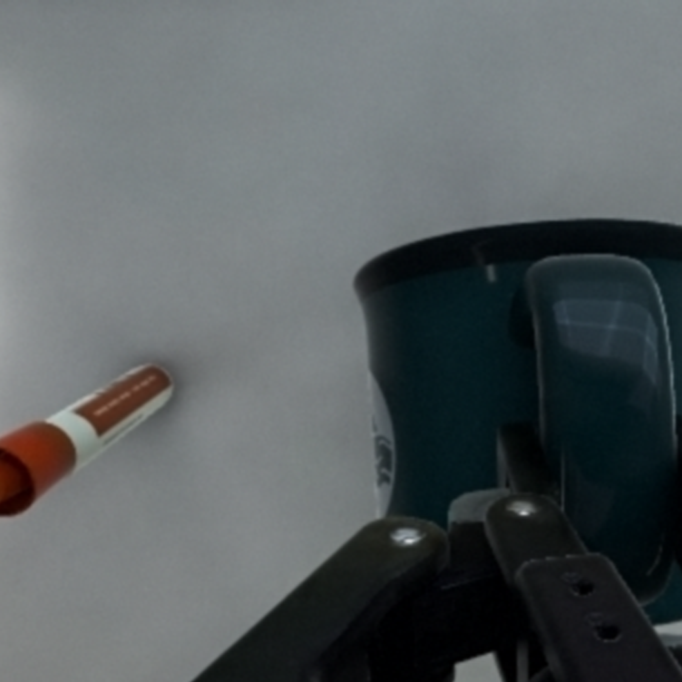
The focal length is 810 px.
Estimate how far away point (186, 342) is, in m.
0.310
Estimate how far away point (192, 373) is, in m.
0.313
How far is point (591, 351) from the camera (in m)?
0.148
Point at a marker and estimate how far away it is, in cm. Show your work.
Position in the image: (88, 417)
Endpoints: (96, 391), (124, 434)
Size in the image = √((124 - 96)² + (434 - 391)²) = 51 px
Real size ≈ 1.6 cm
Depth = focal length · real size / size in the image = 810 · 1.6 / 51 = 25.4 cm
